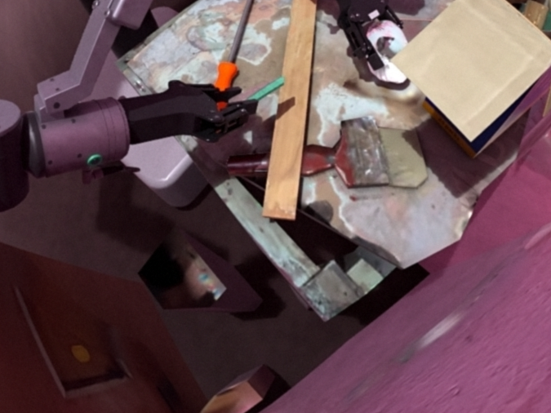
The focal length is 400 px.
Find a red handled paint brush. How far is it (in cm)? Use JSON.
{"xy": [357, 148], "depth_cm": 48.0}
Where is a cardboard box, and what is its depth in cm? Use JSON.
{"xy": [494, 73], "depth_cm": 28.8}
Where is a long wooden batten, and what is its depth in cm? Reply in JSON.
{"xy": [293, 92], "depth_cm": 51.4}
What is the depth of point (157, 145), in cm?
107.1
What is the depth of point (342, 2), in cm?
48.1
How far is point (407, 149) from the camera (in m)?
0.477
